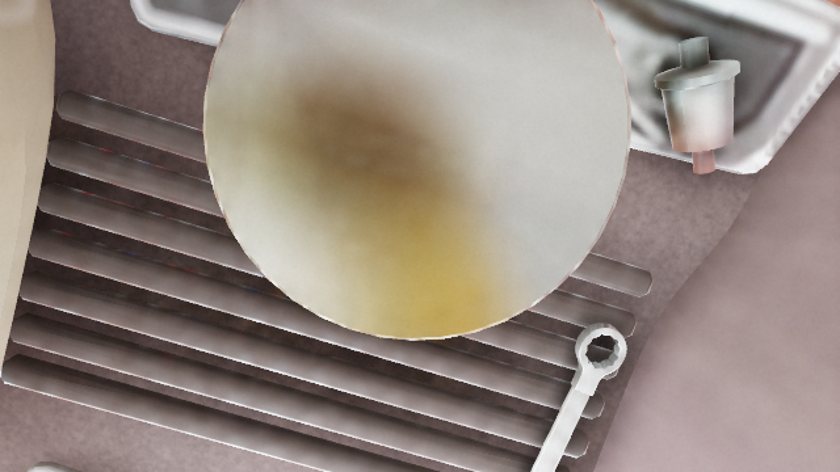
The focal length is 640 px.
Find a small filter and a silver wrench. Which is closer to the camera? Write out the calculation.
Small filter: pixel (708, 129), depth ~ 23.9 cm
Silver wrench: pixel (583, 378), depth ~ 27.3 cm
Comparison: 23.9 < 27.3
Closer: small filter
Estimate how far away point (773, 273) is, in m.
0.26
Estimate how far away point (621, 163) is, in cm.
15.0
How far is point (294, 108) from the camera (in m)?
0.15
